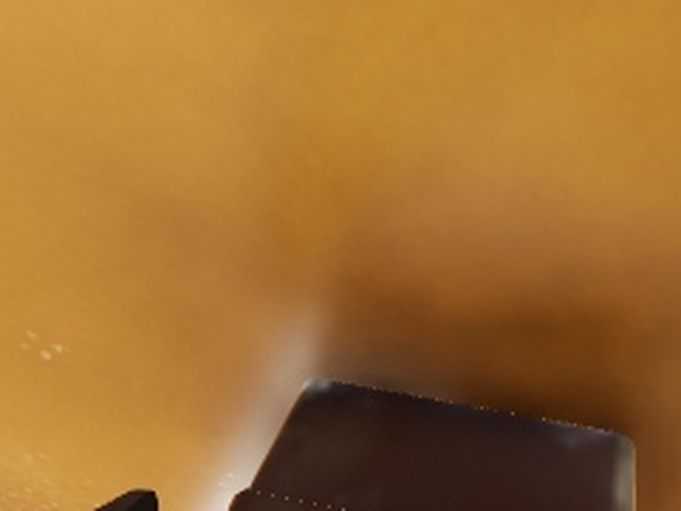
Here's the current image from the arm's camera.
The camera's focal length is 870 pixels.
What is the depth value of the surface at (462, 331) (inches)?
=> Looks like 4.4 in.
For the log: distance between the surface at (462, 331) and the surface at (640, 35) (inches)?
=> It's about 1.8 in.
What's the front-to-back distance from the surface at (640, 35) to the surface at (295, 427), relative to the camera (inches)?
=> Approximately 1.4 in.
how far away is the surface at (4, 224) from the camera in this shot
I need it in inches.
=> Depth: 4.9 in.
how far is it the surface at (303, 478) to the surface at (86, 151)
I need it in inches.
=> Somewhere around 1.9 in.
